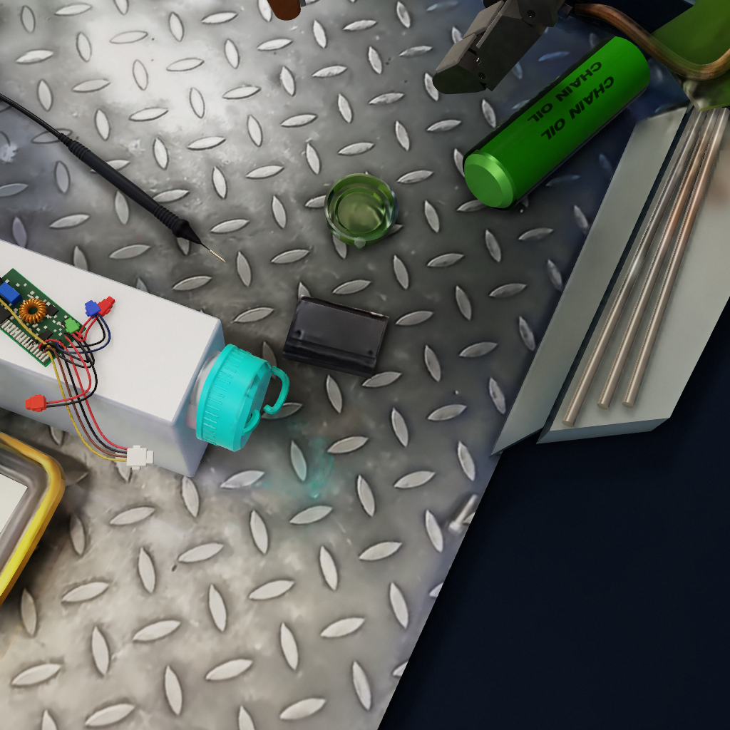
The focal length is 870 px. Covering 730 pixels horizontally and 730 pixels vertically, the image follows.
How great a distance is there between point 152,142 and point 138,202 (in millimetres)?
53

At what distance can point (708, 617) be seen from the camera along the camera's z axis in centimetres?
54.8

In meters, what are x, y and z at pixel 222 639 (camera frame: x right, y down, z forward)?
(-0.080, 0.155, 0.491)

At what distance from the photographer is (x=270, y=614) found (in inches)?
19.62

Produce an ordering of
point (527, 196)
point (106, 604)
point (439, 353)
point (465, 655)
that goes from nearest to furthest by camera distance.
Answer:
1. point (106, 604)
2. point (465, 655)
3. point (439, 353)
4. point (527, 196)

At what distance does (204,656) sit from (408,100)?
0.402 meters

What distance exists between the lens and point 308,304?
1.819 feet

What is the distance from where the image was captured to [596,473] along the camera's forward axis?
22.61 inches

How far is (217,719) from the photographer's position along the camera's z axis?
0.476 meters

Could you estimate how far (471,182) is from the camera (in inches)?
23.33

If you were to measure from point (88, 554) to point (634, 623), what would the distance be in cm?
33.3

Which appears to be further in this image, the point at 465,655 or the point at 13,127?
the point at 13,127

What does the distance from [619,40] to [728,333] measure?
221 mm

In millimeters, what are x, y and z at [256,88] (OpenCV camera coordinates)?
(-78, -198, 624)

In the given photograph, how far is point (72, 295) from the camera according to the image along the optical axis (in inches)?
17.73

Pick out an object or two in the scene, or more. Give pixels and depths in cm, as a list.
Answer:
- loose metal rods (715, 127): 63.7 cm
- small green circuit board (21, 323): 43.5 cm
- black rectangular block (330, 337): 54.8 cm
- green glass cup (353, 212): 59.1 cm
- black multimeter probe (109, 171): 57.7 cm
- green cylinder (500, 159): 56.4 cm

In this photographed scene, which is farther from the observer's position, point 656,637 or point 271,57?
point 271,57

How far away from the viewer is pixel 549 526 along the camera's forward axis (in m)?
0.559
